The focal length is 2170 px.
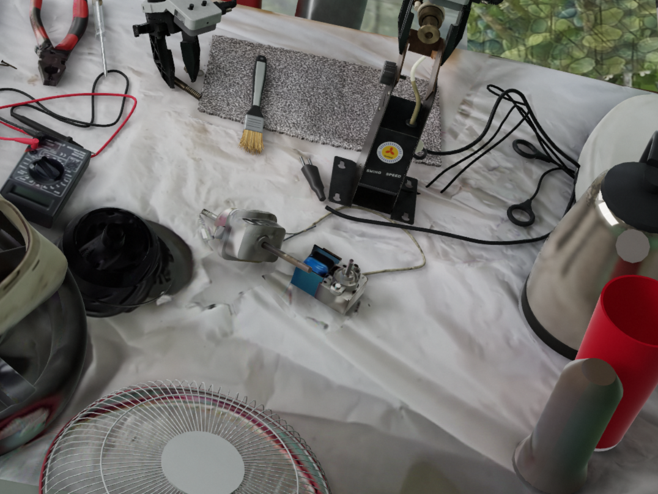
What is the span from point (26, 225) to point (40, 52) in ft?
1.290

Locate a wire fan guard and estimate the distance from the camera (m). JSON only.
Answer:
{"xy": [192, 460], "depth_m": 2.296}

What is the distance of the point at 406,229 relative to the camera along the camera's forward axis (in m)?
2.731

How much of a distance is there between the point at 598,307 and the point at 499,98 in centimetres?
43.4

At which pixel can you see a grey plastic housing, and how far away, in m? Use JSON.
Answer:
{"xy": [19, 290], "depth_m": 2.401}

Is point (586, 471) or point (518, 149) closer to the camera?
point (586, 471)

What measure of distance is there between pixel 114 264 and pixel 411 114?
1.412 feet

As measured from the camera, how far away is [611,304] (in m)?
2.500

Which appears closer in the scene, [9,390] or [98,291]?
[9,390]

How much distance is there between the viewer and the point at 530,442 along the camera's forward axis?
2482mm

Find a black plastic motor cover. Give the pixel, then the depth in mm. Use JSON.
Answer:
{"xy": [113, 250], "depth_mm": 2542}

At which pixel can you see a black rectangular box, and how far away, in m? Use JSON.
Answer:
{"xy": [402, 116], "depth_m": 2.689}

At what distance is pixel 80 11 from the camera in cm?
284.6

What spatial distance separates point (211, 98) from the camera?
2.812 m

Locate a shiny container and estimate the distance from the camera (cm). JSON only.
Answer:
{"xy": [549, 469], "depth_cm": 246.6}

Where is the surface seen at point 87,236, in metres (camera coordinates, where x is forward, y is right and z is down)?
(2.548, -0.283, -0.012)

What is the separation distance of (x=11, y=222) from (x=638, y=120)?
2.897 feet

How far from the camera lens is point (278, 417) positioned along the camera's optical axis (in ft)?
7.970

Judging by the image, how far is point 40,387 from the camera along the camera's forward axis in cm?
236.3

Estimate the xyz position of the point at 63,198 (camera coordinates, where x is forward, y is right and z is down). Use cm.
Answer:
(258.9, -31.6, -5.8)

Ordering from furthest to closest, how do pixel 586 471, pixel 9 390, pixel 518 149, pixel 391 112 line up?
pixel 518 149, pixel 391 112, pixel 586 471, pixel 9 390

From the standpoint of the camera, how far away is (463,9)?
2.633m
